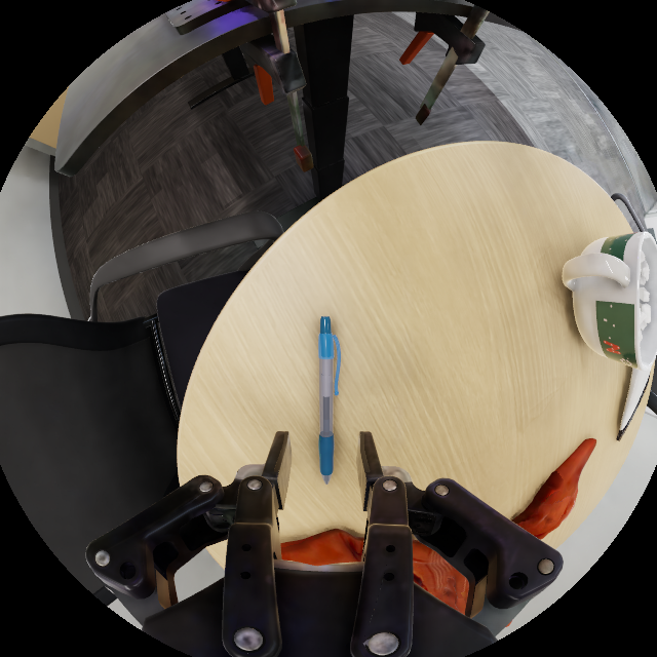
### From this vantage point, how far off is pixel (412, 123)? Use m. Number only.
0.736

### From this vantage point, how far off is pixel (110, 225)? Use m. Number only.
0.793

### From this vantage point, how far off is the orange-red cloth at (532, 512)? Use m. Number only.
0.172

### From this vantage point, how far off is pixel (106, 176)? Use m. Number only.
0.749

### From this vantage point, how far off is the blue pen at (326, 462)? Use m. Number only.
0.165

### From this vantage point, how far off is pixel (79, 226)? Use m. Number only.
0.785

